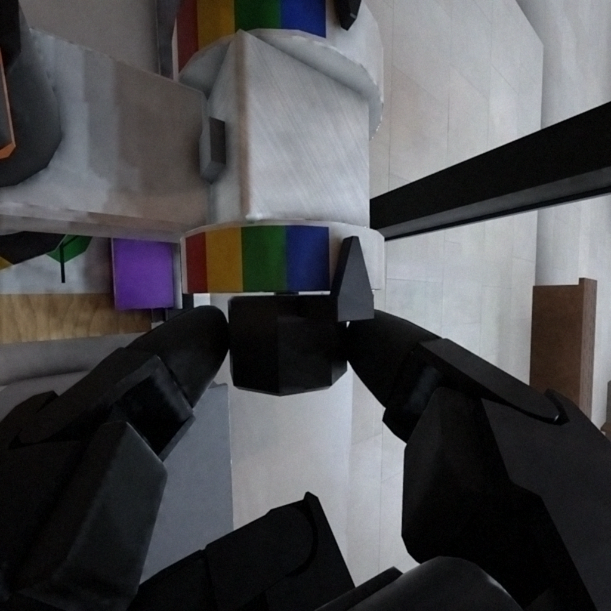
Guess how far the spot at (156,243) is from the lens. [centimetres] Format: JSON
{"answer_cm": 14.1}

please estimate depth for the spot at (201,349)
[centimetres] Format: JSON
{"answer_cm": 7.7}

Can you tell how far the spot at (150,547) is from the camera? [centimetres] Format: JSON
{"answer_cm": 13.7}

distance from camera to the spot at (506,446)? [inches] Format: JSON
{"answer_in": 1.5}

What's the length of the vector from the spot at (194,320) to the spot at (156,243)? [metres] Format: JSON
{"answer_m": 0.084}

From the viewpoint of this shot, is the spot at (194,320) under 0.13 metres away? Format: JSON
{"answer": true}

